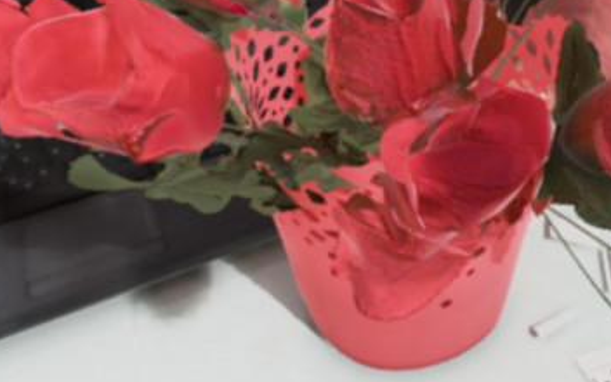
Say the depth of the point at <117, 4>. Round it. Answer: 0.14 meters
camera to the point at <608, 63> distance pls
Round it. Answer: 0.40 meters
Compare the point at <342, 190> with the point at <346, 40>: which one is closer to the camera? Answer: the point at <346, 40>
